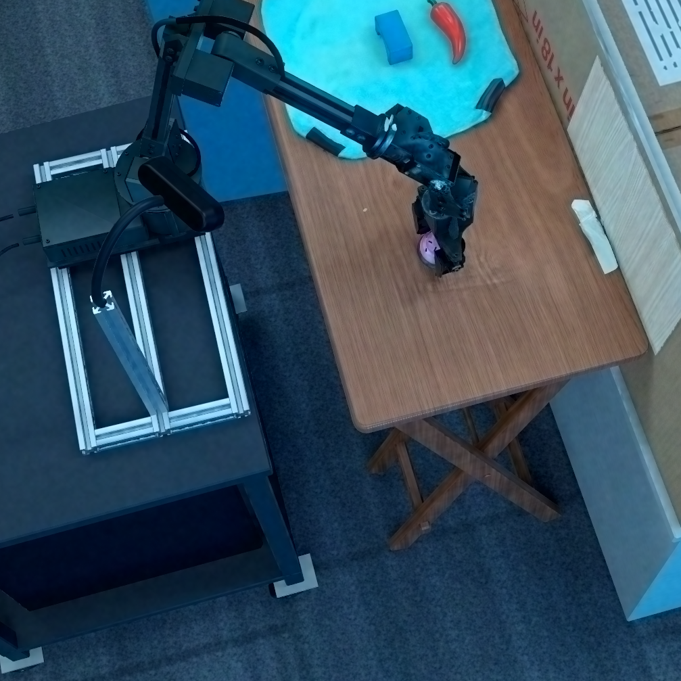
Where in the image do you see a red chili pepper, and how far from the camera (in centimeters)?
(447, 26), 158.3 centimeters

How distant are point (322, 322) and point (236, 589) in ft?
1.74

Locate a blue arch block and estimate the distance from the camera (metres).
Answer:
(389, 24), 1.581 metres

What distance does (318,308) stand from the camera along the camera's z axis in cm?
223.8

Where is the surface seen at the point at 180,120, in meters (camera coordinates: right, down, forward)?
(-0.201, -0.277, 1.632)

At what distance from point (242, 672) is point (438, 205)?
967mm

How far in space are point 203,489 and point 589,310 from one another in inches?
18.67

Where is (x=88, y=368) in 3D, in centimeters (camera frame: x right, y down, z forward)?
(-29.2, 3.2, 150.1)

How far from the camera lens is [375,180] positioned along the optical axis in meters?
1.53

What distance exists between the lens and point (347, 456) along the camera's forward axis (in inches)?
83.70

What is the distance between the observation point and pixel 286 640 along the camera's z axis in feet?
6.60

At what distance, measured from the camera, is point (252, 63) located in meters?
1.21

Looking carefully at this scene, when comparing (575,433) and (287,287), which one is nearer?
(575,433)

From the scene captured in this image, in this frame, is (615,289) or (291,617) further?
(291,617)

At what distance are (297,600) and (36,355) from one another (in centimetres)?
71.3

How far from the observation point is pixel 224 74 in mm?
1186

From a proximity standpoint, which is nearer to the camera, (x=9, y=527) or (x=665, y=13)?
(x=9, y=527)

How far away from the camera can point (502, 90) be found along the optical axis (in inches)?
61.34

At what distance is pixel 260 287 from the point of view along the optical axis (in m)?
2.26
